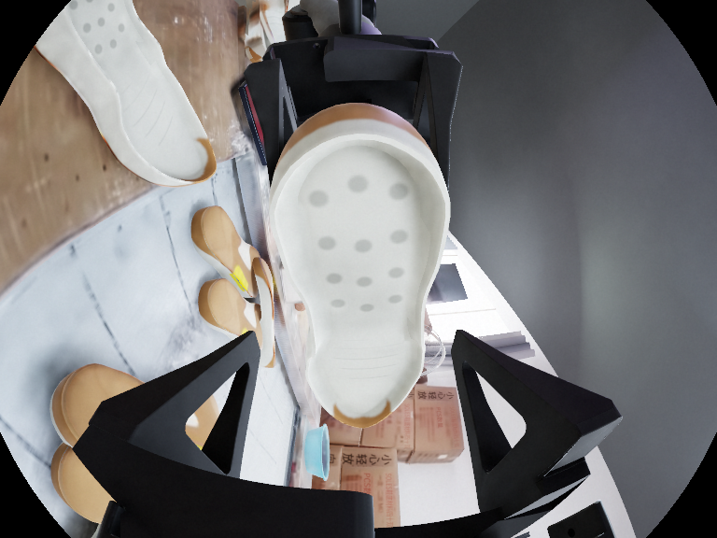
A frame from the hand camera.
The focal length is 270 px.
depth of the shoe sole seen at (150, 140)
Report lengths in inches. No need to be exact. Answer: 7 inches
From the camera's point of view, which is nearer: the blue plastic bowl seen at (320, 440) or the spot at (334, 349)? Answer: the spot at (334, 349)
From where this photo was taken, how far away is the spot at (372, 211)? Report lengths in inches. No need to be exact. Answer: 4 inches
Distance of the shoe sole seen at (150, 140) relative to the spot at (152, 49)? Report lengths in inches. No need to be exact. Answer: 3 inches
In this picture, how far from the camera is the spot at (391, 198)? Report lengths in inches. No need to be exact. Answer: 4 inches
